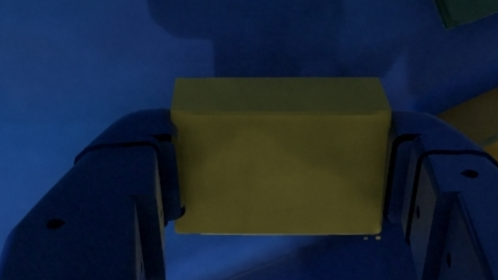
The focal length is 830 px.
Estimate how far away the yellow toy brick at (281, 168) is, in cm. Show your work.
True size ≈ 1.8 cm
Endpoints: (281, 76), (281, 234)
Apparent size = 234 - 76 = 158 px
Depth = focal length × true size / apparent size = 830 × 1.8 / 158 = 9.5 cm
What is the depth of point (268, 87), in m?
0.095
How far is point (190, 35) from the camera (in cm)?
11.4
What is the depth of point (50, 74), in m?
0.117
